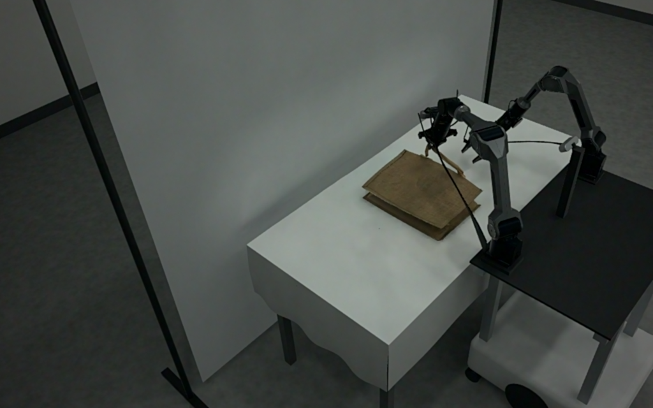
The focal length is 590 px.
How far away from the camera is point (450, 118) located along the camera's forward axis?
2042mm

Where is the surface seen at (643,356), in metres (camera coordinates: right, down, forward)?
(1.237, 0.597, 2.318)

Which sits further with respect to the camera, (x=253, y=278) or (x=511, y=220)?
(x=253, y=278)

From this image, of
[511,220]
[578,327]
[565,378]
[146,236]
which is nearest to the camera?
[511,220]

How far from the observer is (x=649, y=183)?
136.31 inches

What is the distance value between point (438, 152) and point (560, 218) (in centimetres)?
49.5

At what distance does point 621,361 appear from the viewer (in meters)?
2.309

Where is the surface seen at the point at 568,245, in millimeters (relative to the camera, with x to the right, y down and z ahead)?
(820, 139, 2011)

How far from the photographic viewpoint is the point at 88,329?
2888 millimetres

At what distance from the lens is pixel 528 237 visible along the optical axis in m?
2.049

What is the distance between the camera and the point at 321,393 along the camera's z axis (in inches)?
100.69

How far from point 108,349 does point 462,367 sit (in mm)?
1636

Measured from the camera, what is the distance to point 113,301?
9.898ft

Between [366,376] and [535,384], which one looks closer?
[366,376]

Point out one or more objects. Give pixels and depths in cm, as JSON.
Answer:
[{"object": "brown bag", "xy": [435, 198], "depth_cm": 224.1}]

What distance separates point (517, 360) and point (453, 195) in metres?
0.713

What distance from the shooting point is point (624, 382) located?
2.238 metres

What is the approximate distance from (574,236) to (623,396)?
66.8 cm
